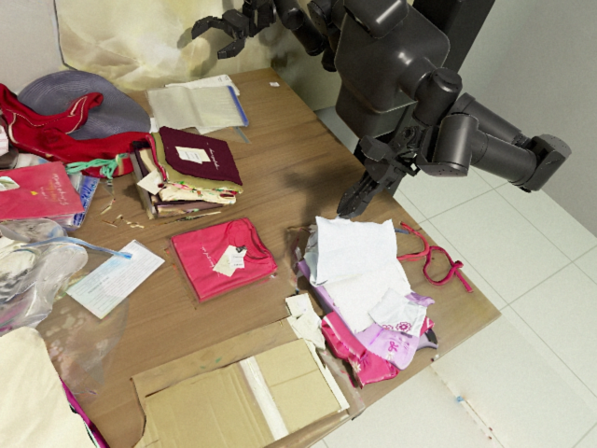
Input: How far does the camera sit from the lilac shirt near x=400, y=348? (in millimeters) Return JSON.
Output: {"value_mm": 1150}
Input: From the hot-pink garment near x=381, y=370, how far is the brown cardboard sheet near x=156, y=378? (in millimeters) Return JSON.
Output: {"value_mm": 495}
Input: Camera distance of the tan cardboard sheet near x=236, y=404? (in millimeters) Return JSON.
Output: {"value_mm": 1051}
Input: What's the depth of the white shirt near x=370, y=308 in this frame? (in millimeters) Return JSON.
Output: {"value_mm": 1225}
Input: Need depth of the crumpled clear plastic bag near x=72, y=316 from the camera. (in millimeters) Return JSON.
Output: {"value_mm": 1066}
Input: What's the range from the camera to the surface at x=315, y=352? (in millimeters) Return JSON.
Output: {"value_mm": 1169}
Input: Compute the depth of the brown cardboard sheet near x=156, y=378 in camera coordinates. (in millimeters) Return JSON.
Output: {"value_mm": 1055}
